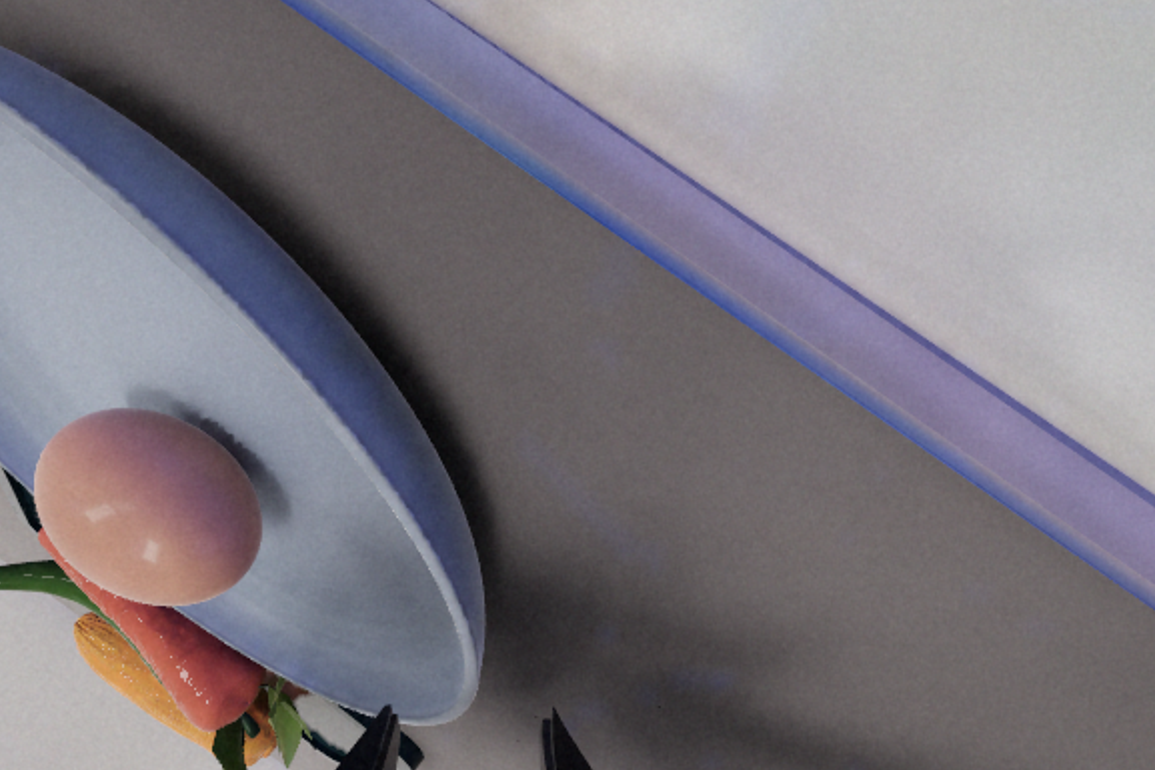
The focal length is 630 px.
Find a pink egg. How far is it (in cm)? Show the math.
Location: (137, 539)
Endpoints: (42, 454), (253, 559)
Size in the image = √((253 - 42)² + (559 - 454)²) = 236 px
Physical size ≈ 5.3 cm
Depth = focal length · physical size / size in the image = 630 · 5.3 / 236 = 14.1 cm
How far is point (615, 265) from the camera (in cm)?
8.2
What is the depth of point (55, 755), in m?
0.642
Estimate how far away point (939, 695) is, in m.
0.106
